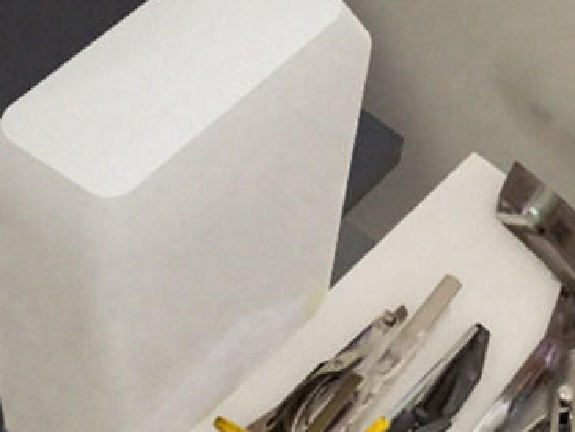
the white canister at <178, 151> vs the hammer at <550, 225> nearer:
white canister
the spot at pixel <159, 29> vs the spot at pixel <318, 285> nearer:
spot at pixel <159, 29>
the spot at pixel <13, 32> vs the spot at pixel <115, 226> nearer:
spot at pixel <115, 226>
the spot at pixel <336, 63> vs the spot at pixel <530, 415> nearer:
spot at pixel <336, 63>
distance camera to the spot at pixel <93, 220> (inches):
29
distance from the hammer at <550, 225> to the white canister at <178, 151> (inches):
17
the spot at pixel <530, 415> to the spot at pixel <159, 29> dist (inches):
16
